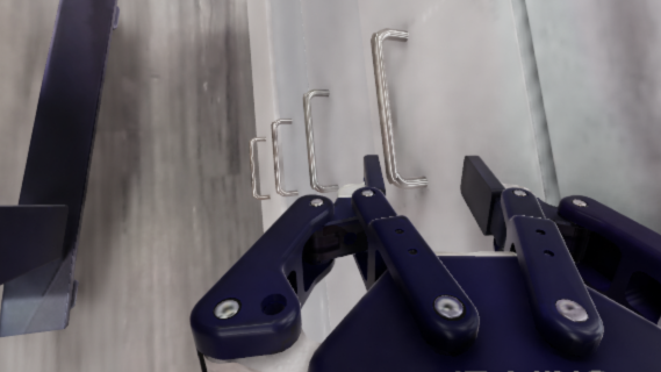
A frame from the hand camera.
To get my fingers lined up with the point at (335,28), which way and how far do I move sideways (m)?
Lining my fingers up with the point at (335,28) takes a sideways move of 0.054 m left.
which one closer to gripper, the point at (495,107) or the point at (295,191)?
Of the point at (495,107) and the point at (295,191), the manipulator's fingertips sit nearer to the point at (495,107).
in my own camera frame should I move up or down so I'm pointing straight at the point at (335,28)
Seen from the hand camera, aiming at the point at (335,28) calls for a shift up.
Along the tool's pointing axis, how far past the tip is the point at (335,28) (m)?
Counting only the direction the gripper points, the point at (335,28) is ahead of the jaw tips by 0.204 m.
